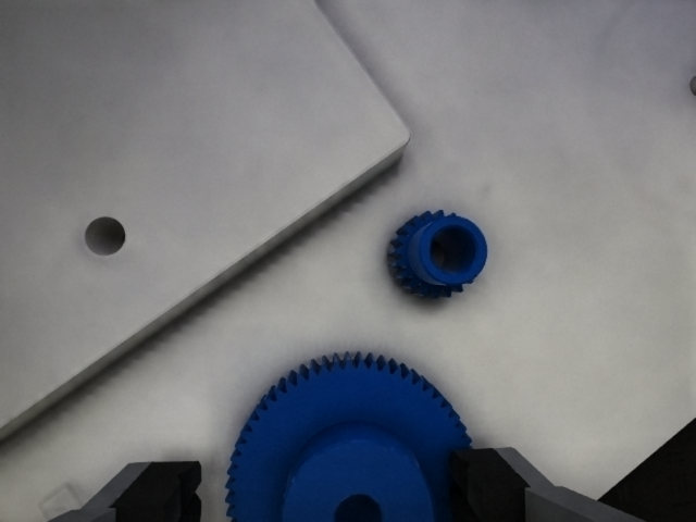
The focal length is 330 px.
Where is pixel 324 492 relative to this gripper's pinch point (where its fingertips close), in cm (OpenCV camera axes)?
(0.0, -0.4, -0.9)

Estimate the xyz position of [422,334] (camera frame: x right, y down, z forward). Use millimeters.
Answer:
(21, 21, 94)

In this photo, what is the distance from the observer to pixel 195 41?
0.082 meters

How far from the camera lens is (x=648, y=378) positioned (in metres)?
0.096

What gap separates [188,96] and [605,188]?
0.387 feet

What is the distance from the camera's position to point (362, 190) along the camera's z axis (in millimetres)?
95

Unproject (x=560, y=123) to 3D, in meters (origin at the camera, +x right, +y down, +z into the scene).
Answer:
(0.063, -0.041, 0.099)

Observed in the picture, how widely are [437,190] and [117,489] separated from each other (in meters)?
0.100

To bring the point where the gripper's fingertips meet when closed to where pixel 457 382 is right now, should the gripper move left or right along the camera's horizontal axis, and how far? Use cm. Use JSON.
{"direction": "right", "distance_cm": 3.5}

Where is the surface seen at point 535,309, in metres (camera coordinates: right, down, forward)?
(0.054, 0.014, 0.096)

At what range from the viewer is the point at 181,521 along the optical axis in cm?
6.8

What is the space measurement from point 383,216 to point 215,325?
0.182 feet

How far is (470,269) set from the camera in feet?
0.241

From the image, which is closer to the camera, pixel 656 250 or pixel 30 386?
pixel 30 386

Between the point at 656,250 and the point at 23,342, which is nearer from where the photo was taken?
the point at 23,342

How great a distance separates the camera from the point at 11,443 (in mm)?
87

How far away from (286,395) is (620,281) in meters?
0.100

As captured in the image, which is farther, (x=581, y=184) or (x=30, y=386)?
(x=581, y=184)

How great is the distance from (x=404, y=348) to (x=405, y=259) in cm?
2.7

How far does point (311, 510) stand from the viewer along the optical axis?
0.230ft

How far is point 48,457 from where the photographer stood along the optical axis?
87mm

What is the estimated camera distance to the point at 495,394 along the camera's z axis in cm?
9.4

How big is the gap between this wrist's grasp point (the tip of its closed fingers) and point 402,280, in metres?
0.054

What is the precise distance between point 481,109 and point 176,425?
124 millimetres
